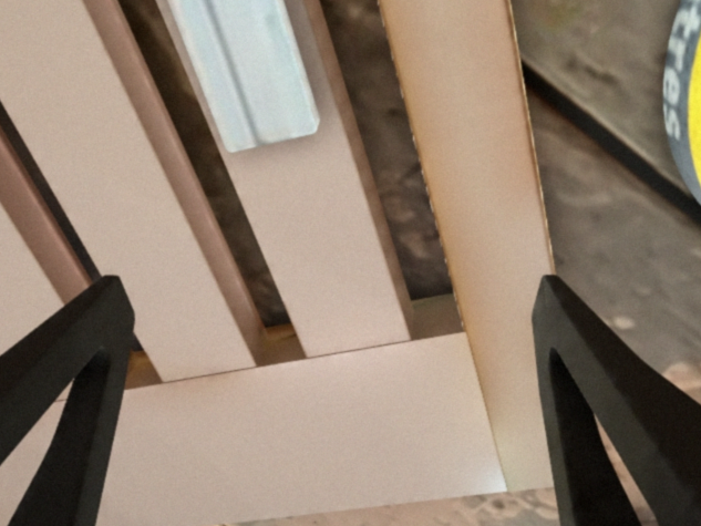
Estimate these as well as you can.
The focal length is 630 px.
Question: How far is point (285, 292) away from point (263, 178) (centimeters)? A rough figure will do. Tell me briefly.
Answer: That's roughly 5 cm.

Question: depth of point (450, 305)
(in centimeters) A rough figure will do. Tell me briefly.
Answer: Looks like 26 cm.

Question: How far back from the lens is point (398, 369) (centimeters)? A rough figure will do. Tell me briefly.
Answer: 25 cm from the camera.

Question: In the actual world, point (450, 305) is how far from point (212, 220) (centimeters)? A rough figure will do. Tell me briefly.
Answer: Close to 10 cm.

Question: distance from camera to point (285, 292) (centimeters)? A rough figure will do. Tell me briefly.
Answer: The camera is 24 cm from point (285, 292).

Question: How far does point (287, 182) sit from point (422, 465) (centimeters)? A rough figure will do. Tell me briefly.
Answer: Close to 14 cm.

Question: How far does the camera sit from point (422, 465) (centimeters)? A rough figure will do. Tell me briefly.
Answer: It's roughly 28 cm from the lens.

Question: Let me know the depth of point (212, 220). (in centimeters) A rough figure will do. Tell me briefly.
Answer: About 25 cm.

